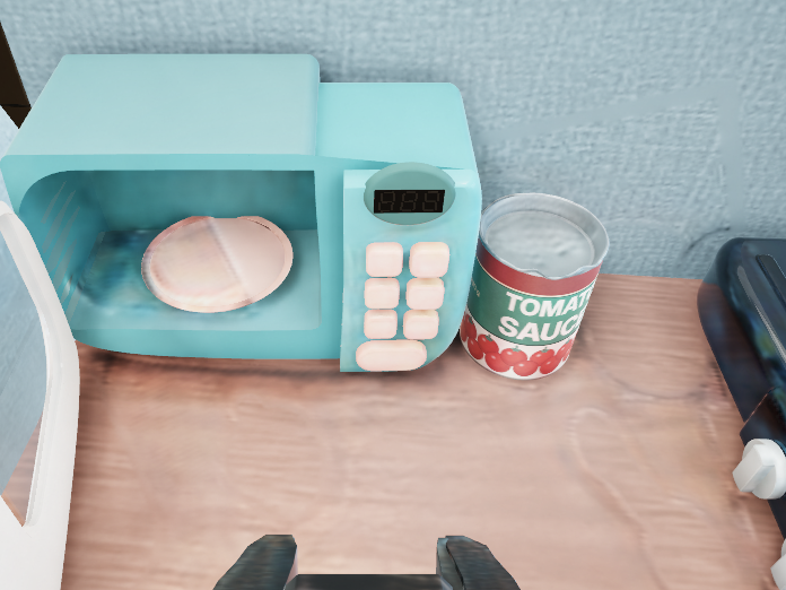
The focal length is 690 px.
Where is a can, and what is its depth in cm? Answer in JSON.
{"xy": [527, 251], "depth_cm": 35.9}
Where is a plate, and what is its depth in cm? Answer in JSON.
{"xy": [243, 272], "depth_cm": 39.7}
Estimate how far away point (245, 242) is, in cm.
41.5
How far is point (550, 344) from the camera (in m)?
0.370
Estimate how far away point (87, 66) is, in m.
0.352
